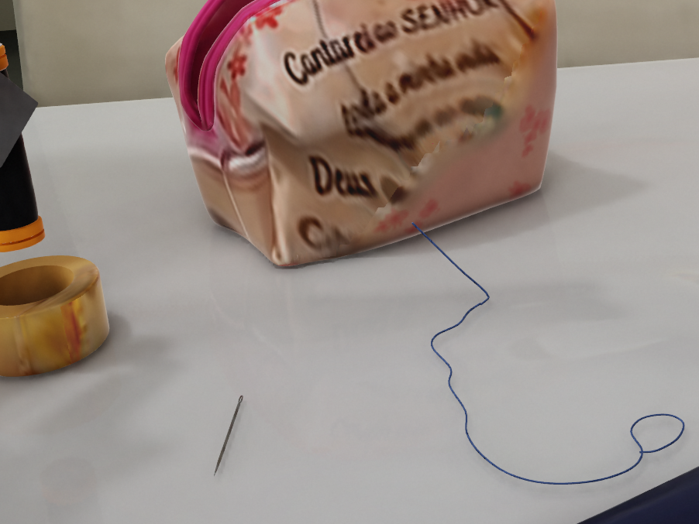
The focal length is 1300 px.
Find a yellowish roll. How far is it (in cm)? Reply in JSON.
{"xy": [22, 318], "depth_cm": 38.7}
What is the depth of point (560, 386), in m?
0.353
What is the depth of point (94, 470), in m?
0.343
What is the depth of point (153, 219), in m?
0.503
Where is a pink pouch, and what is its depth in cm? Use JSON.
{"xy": [336, 40], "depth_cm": 42.1}
